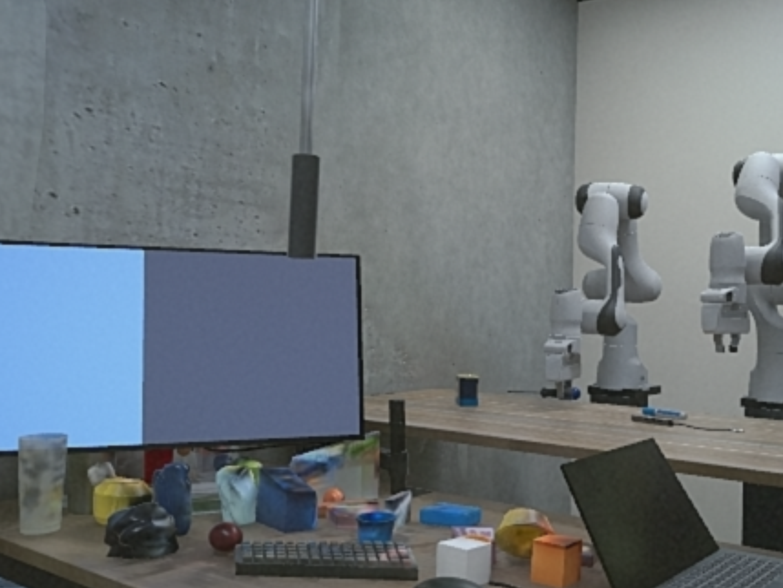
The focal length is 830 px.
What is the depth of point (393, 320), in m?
2.559
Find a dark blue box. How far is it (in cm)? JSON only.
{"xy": [285, 514], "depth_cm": 144.1}
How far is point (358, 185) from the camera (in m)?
2.438
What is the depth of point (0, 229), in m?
1.629
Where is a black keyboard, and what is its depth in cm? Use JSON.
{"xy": [342, 567], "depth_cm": 120.8}
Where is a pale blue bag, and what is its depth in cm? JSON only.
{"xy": [236, 510], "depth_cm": 147.5}
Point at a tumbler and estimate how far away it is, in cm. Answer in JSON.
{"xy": [52, 459], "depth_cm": 138.5}
